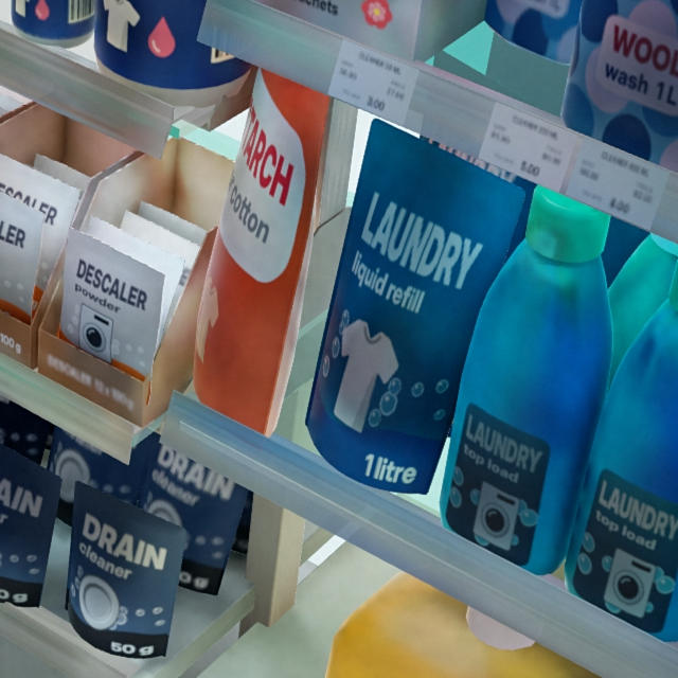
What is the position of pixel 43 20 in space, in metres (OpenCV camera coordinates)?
(-0.194, -0.210, 1.311)

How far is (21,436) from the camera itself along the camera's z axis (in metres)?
1.664

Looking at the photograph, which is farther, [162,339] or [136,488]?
[136,488]

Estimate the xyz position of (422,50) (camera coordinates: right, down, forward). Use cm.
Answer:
(4.7, -16.4, 113.4)

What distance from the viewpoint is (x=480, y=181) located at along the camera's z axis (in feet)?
3.827

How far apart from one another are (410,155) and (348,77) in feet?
0.270

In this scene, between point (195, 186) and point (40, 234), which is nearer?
point (40, 234)

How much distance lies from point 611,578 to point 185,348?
360 mm

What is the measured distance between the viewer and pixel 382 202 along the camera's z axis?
1.206 metres

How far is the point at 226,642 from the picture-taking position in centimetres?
186.7

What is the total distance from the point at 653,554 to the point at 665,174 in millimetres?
255

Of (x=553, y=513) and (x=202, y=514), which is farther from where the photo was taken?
(x=202, y=514)

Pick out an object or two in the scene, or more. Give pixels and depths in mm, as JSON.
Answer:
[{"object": "starch bag", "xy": [283, 190], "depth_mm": 1233}]

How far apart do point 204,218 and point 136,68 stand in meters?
0.229

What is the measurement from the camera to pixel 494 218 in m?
1.173

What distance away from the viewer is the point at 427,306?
1212mm

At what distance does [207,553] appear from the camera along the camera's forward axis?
5.217ft

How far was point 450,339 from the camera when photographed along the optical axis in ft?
4.008
